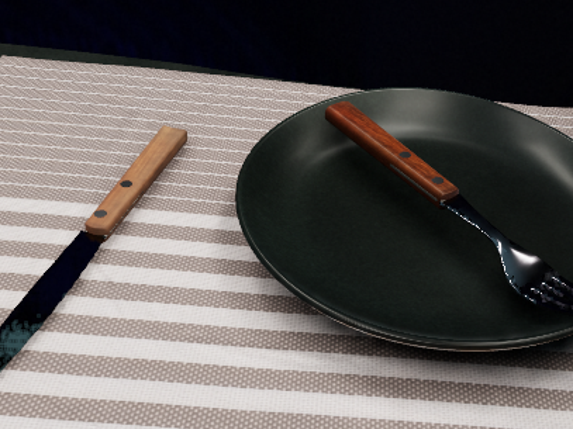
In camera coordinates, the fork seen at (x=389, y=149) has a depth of 415 millimeters.
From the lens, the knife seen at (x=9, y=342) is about 349 millimeters away.
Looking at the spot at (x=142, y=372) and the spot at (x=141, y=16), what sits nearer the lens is the spot at (x=142, y=372).
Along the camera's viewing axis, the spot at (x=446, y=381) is 336 millimeters out.
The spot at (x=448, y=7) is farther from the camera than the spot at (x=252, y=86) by 766 millimeters.
